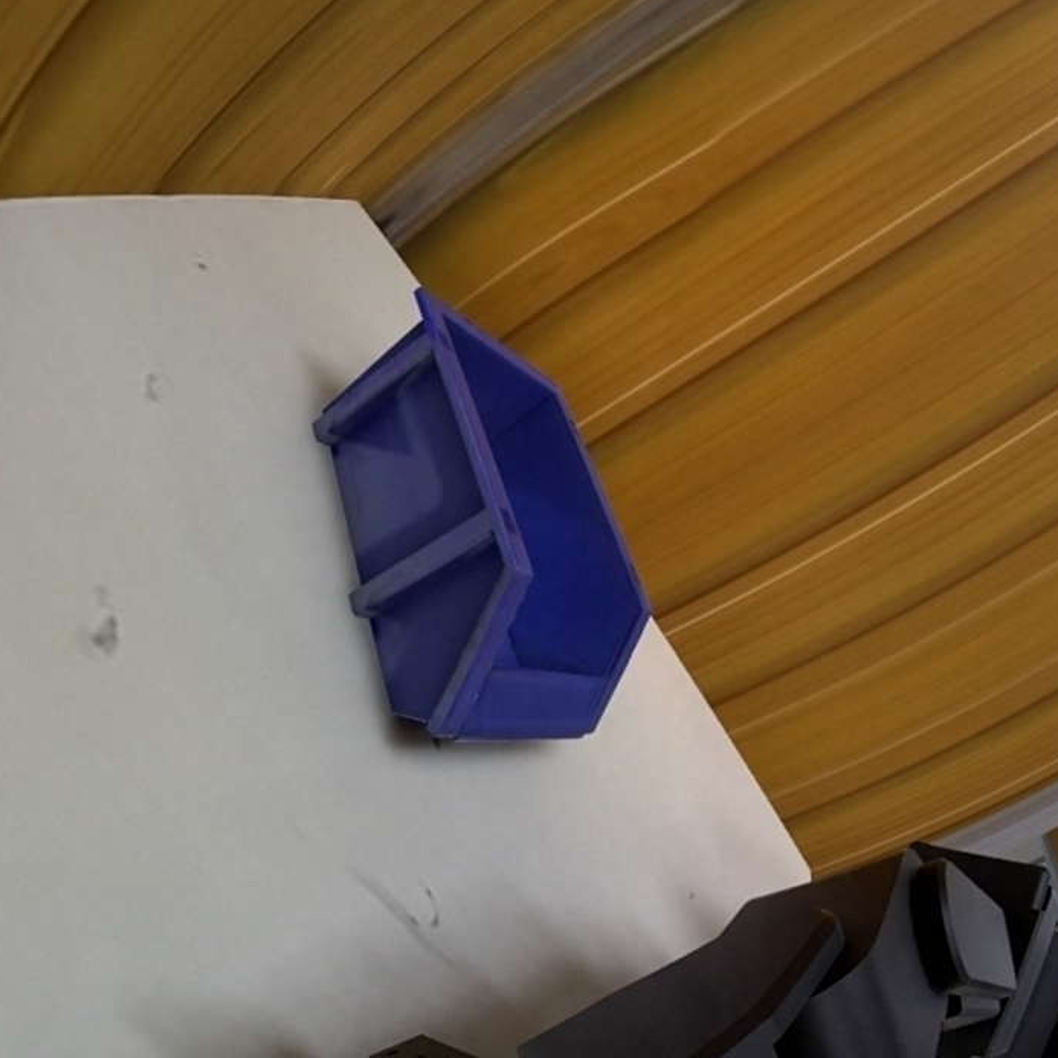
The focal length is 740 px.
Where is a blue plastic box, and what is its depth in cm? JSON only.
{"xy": [561, 611], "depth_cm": 35.5}
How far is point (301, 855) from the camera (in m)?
0.21
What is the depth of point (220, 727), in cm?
21.3
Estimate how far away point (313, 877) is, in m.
0.21
